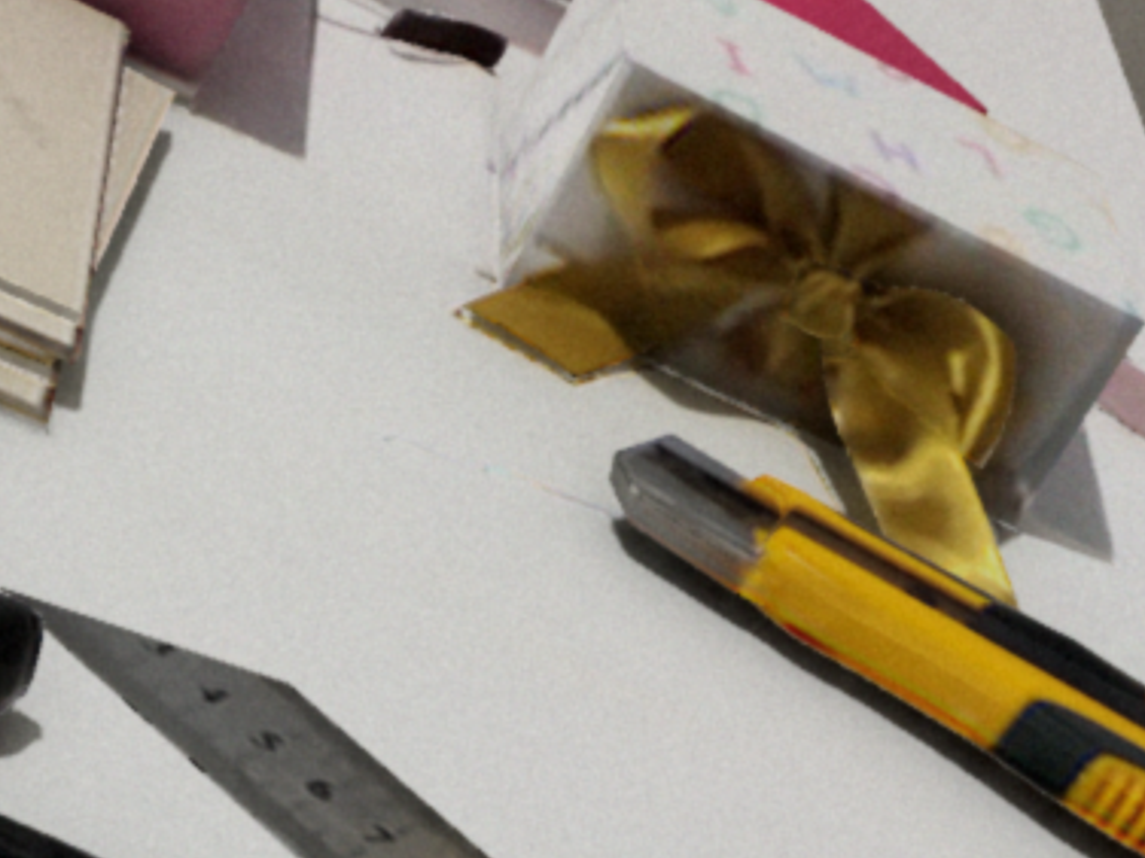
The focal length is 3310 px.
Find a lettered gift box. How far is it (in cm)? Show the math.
Location: (790, 254)
Opposite edges: (514, 110), (1090, 407)
Apparent size = √((1090 - 514)² + (407 - 110)²) = 648 px
Actual size ≈ 12.1 cm
Distance from the camera = focal length × actual size / apparent size = 3310 × 12.1 / 648 = 61.8 cm
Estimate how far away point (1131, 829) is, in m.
0.53
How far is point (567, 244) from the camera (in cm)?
57.9
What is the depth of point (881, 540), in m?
0.55
